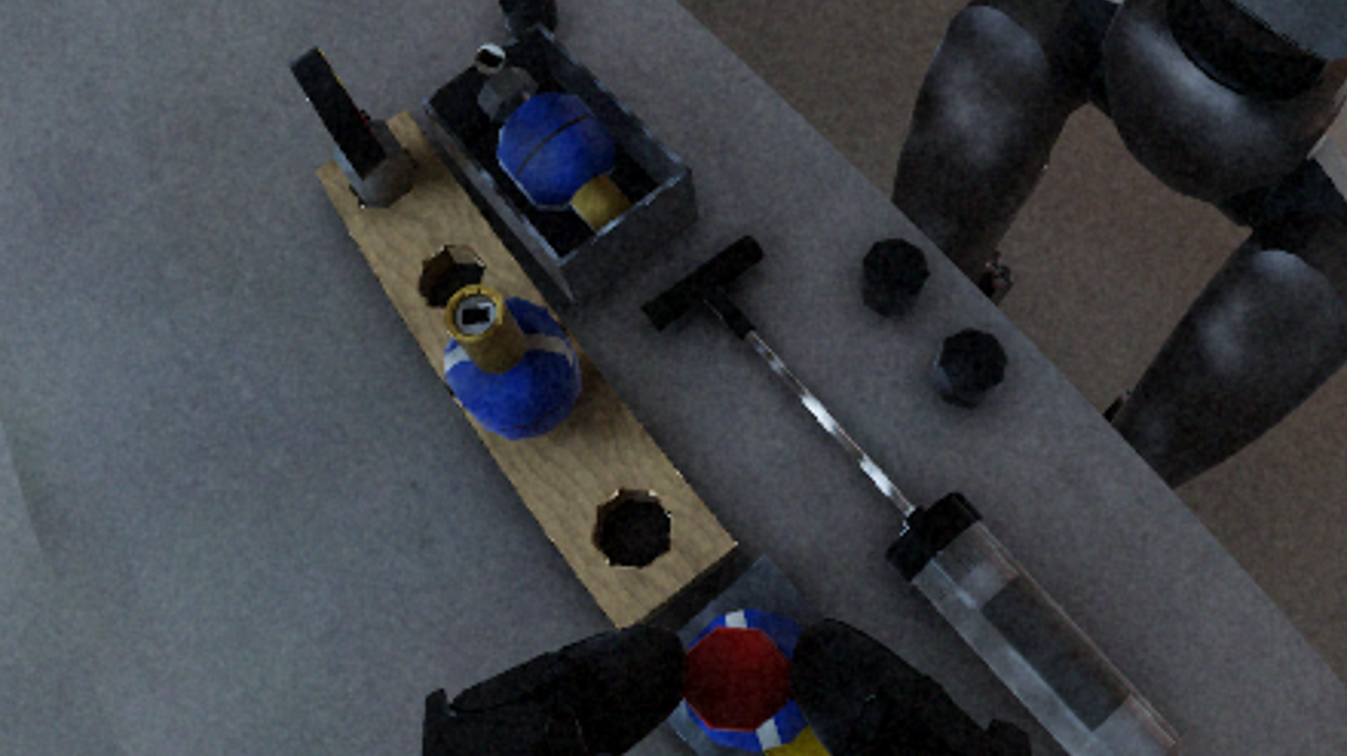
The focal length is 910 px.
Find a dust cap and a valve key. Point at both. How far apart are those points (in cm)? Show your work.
Dust cap: pixel (901, 261), depth ~ 38.4 cm
Valve key: pixel (745, 684), depth ~ 17.4 cm
Difference in the image plane ~ 11.4 cm
Depth difference = 38.4 - 17.4 = 21.0 cm
Distance = sqrt(difference in the image plane**2 + depth difference**2) = sqrt(11.4**2 + 21.0**2) = 23.9 cm
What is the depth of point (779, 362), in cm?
37.5
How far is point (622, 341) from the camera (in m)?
0.395
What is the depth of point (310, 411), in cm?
38.1
